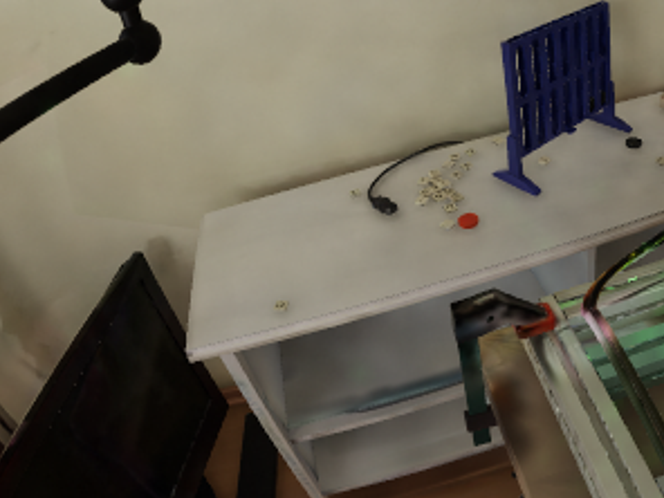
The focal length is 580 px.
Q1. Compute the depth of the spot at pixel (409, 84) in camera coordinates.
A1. 104.5 centimetres

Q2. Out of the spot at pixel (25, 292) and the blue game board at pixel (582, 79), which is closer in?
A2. the blue game board at pixel (582, 79)

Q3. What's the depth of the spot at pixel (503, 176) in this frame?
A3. 91.4 centimetres

